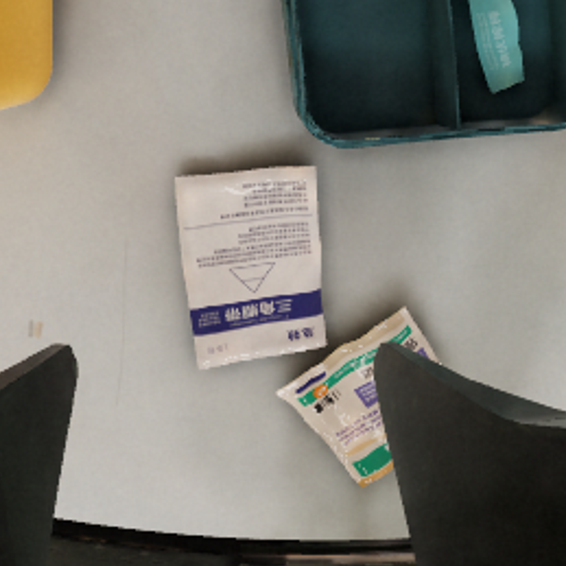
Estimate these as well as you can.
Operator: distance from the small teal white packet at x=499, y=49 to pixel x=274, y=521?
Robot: 32.5 cm
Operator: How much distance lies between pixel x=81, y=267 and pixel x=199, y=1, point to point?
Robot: 14.9 cm
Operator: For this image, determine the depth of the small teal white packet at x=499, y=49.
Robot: 24.8 cm
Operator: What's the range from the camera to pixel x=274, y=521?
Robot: 35.5 cm
